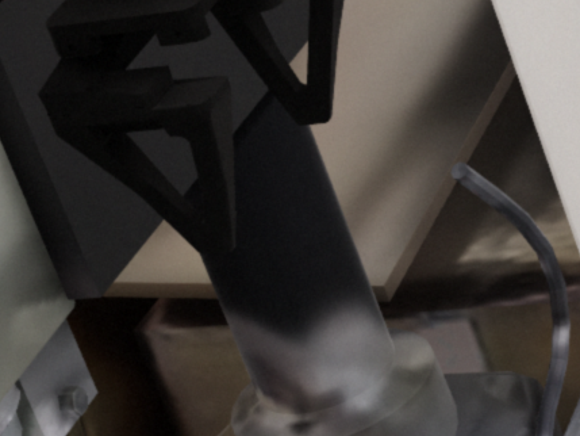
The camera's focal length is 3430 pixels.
| closer one (the point at (498, 428), the point at (49, 183)) | The point at (49, 183) |
| the point at (318, 247) depth (from camera) | 1.88 m |
| the point at (222, 171) depth (from camera) | 1.22 m |
| farther from viewpoint the point at (61, 267) vs the point at (346, 429) | The point at (346, 429) |
| distance the point at (61, 267) to the point at (410, 344) | 0.42 m |
